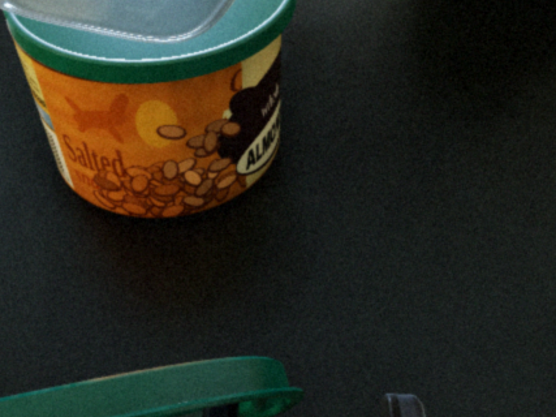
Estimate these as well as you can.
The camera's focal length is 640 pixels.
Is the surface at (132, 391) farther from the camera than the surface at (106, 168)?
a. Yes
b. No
b.
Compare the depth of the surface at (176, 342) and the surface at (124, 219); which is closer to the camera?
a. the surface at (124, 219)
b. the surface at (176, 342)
b.
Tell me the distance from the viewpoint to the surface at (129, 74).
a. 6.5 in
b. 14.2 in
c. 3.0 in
a.
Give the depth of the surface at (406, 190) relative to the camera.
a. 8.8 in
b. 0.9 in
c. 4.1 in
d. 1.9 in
a.
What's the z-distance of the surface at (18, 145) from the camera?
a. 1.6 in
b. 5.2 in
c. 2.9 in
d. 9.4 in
d.
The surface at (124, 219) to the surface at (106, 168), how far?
0.9 in.
